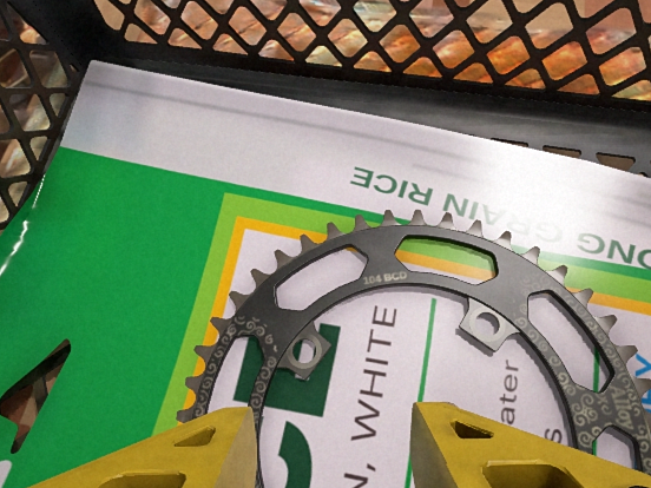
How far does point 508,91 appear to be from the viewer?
0.218m

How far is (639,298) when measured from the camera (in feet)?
0.639

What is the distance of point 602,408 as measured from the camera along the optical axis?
0.179 metres

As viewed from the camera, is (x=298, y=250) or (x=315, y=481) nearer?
(x=315, y=481)

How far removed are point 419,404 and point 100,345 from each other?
0.154 meters

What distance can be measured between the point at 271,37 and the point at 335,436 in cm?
16.3

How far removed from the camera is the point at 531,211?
0.683 feet

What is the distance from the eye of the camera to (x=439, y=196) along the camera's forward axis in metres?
0.214

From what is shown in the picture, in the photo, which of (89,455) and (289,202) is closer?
(89,455)

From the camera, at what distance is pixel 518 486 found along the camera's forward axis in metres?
0.071

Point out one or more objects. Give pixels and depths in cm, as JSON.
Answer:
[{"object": "grey chainring", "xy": [381, 265], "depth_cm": 20.3}]

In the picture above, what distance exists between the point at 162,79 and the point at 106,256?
0.084m

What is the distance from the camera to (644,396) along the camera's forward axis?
0.184m

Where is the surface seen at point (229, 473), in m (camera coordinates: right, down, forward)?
(-0.014, 0.033, 0.074)

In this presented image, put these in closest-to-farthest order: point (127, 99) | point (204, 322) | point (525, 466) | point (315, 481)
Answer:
point (525, 466) < point (315, 481) < point (204, 322) < point (127, 99)

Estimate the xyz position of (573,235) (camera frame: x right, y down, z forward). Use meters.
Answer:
(0.099, -0.004, 0.204)

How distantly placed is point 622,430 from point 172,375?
0.529 feet

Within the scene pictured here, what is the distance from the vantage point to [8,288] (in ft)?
0.675
